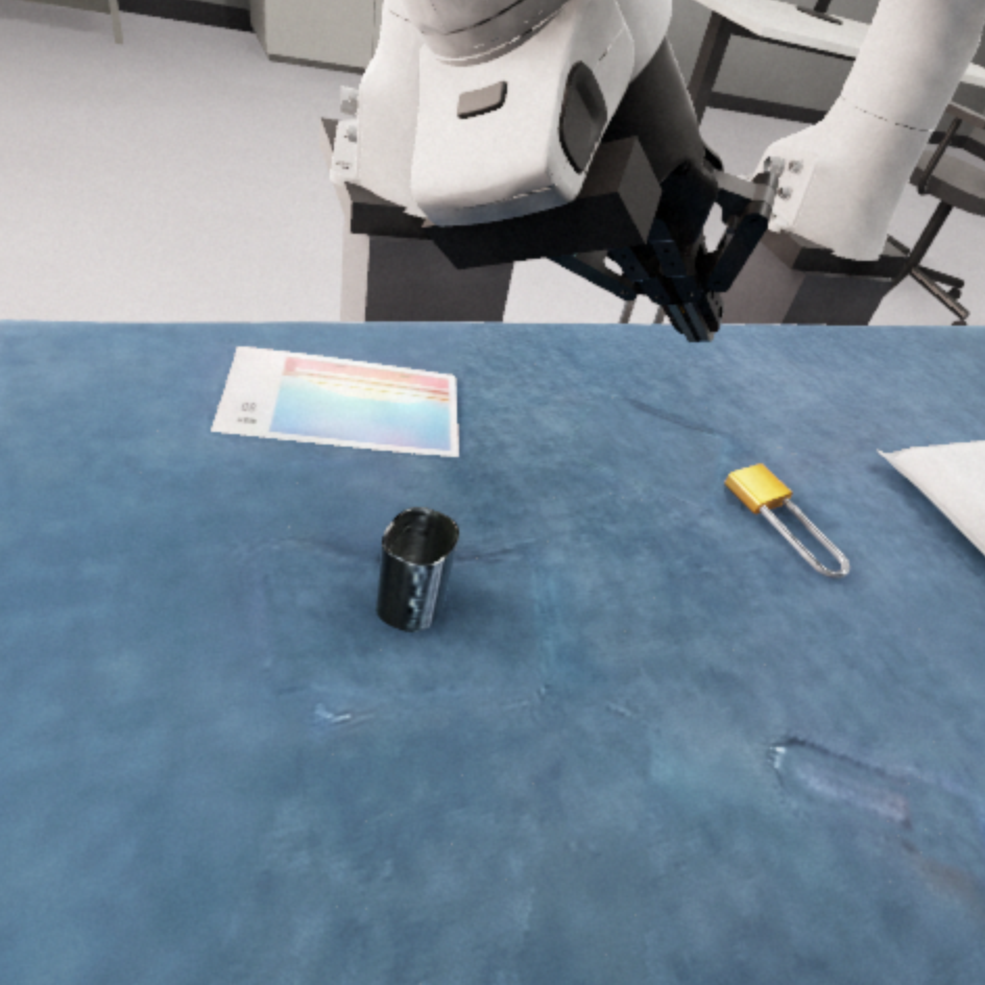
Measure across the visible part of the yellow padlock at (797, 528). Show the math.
Real size ≈ 10.0 cm
Opposite edges: (738, 469), (845, 575)
Apparent size = √((845 - 738)² + (575 - 469)²) = 151 px
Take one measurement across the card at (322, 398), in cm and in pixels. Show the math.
Real size ≈ 14.4 cm
Opposite edges: (225, 388), (456, 414)
Apparent size = √((456 - 225)² + (414 - 388)²) = 232 px
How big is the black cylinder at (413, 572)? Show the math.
Real size ≈ 6.1 cm
Opposite edges: (402, 630), (426, 507)
Apparent size = √((426 - 402)² + (630 - 507)²) = 125 px
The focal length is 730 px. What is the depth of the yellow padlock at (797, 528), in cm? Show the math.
Distance from the camera = focal length · real size / apparent size = 730 · 10.0 / 151 = 48.3 cm
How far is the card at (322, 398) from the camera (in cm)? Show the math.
Distance from the camera = focal length · real size / apparent size = 730 · 14.4 / 232 = 45.3 cm
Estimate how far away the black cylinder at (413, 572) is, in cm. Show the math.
Distance from the camera = focal length · real size / apparent size = 730 · 6.1 / 125 = 35.6 cm
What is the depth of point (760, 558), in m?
0.466
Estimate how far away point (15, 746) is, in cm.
28.0
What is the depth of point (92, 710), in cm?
29.6
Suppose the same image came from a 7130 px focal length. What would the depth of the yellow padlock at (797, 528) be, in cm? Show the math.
Distance from the camera = focal length · real size / apparent size = 7130 · 10.0 / 151 = 472.2 cm
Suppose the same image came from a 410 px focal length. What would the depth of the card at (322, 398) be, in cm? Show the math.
Distance from the camera = focal length · real size / apparent size = 410 · 14.4 / 232 = 25.4 cm
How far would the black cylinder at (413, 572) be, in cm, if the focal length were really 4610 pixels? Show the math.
Distance from the camera = focal length · real size / apparent size = 4610 · 6.1 / 125 = 225.0 cm
